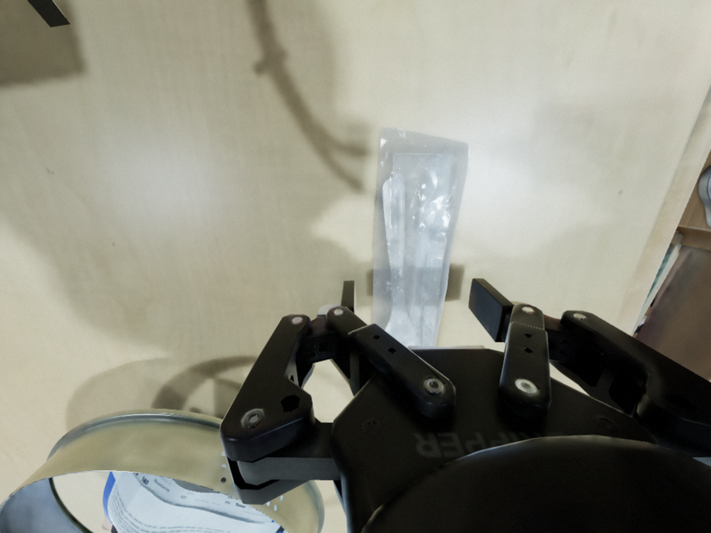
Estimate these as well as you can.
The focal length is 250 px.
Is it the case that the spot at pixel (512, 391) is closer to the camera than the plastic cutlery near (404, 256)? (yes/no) yes
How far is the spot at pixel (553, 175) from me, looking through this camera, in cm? Around 15.3 centimetres.
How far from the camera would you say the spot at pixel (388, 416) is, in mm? It's roughly 69 millimetres from the lens.
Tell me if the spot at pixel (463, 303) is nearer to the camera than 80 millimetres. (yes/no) no
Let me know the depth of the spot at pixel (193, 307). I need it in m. Estimated at 0.189 metres.
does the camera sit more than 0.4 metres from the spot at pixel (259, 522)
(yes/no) no
